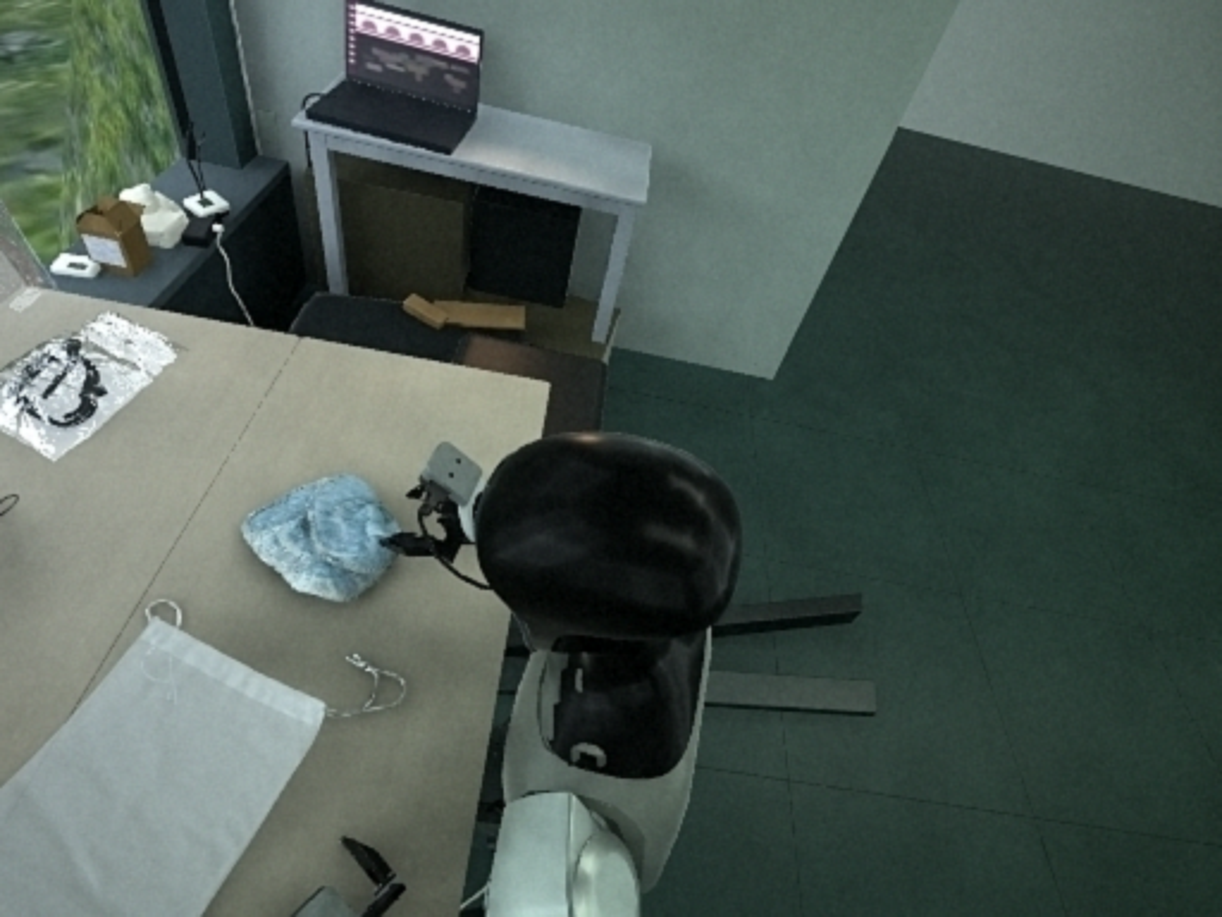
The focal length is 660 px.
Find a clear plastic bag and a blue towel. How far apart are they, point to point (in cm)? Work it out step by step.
Clear plastic bag: pixel (68, 402), depth ≈ 82.9 cm
Blue towel: pixel (344, 519), depth ≈ 78.8 cm
Offset across the image ≈ 38.9 cm
Depth offset = 82.9 − 78.8 = 4.1 cm
Total distance = √(offset across the image² + depth offset²) = √(38.9² + 4.1²) = 39.1 cm
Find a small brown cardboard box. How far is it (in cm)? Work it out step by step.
Location: (120, 220)
Edge pixels: (106, 195), (118, 274)
Apparent size = √((118 − 106)² + (274 − 195)²) = 80 px
Actual size ≈ 17.3 cm
Depth = focal length × actual size ÷ apparent size = 660 × 17.3 ÷ 80 = 142.7 cm
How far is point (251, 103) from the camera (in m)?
1.900
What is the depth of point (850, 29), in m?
1.663
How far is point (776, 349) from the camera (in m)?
2.383
